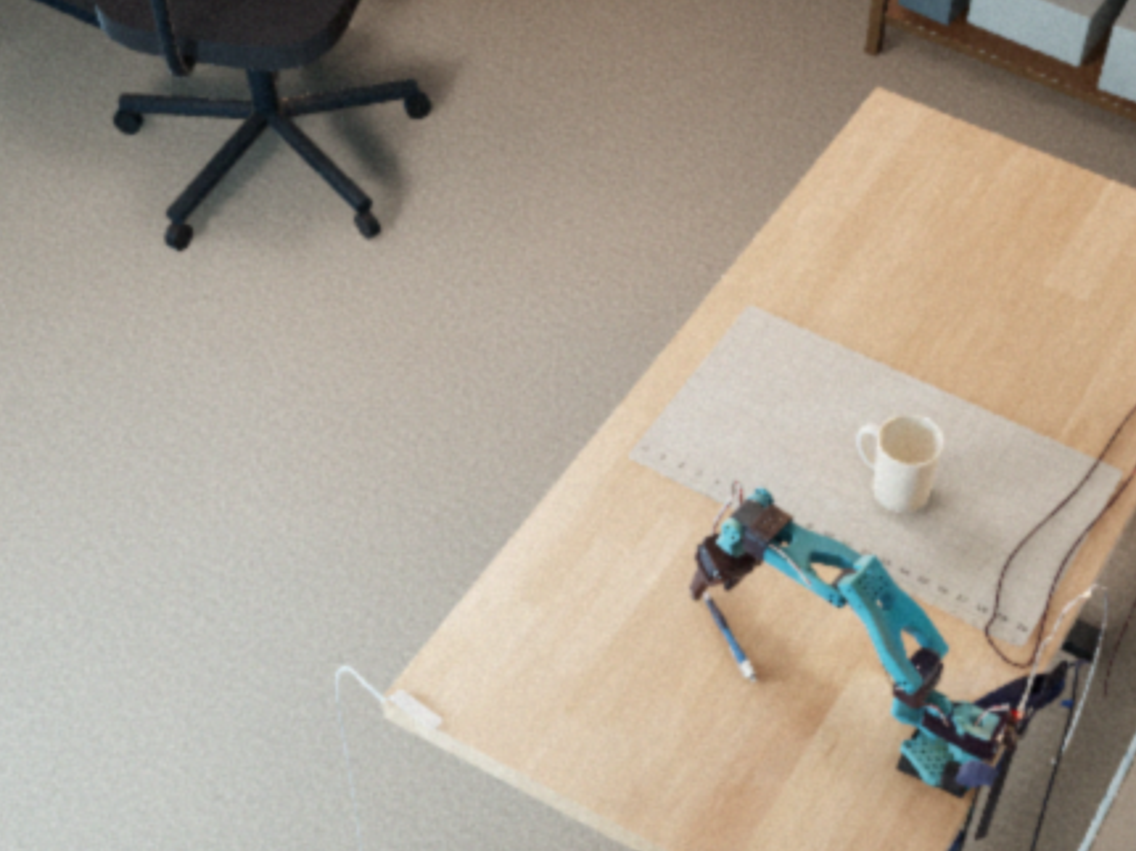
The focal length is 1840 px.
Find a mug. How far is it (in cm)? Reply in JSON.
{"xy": [907, 458], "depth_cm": 222.9}
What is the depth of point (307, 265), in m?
3.62
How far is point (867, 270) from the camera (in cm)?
245.5
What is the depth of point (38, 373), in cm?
341.7
